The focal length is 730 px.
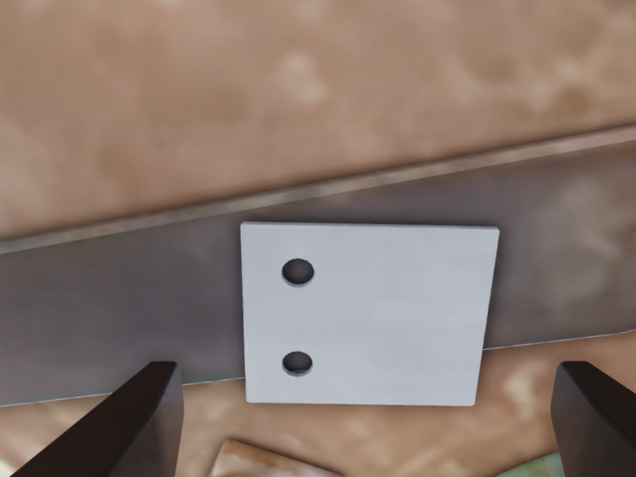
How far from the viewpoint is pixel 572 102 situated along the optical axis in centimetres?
11.7

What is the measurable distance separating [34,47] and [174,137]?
2.5cm

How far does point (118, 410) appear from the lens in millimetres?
94

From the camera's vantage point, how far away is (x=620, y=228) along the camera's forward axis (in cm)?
12.1

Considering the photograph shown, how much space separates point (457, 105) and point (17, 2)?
0.228ft

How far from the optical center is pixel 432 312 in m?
0.127

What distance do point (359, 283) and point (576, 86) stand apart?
4.7 cm

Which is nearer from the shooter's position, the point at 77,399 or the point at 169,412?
the point at 169,412

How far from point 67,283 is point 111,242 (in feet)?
0.039

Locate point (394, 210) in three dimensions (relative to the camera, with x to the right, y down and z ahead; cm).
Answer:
(1.3, -0.5, 12.0)

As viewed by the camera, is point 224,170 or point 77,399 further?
point 77,399

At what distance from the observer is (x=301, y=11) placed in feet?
0.363

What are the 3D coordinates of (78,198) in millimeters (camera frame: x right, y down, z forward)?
(-41, -7, 125)

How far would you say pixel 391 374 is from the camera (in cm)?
13.2

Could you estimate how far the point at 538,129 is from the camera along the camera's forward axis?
11.9 cm

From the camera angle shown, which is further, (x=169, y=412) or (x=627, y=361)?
(x=627, y=361)

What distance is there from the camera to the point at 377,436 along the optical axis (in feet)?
0.484
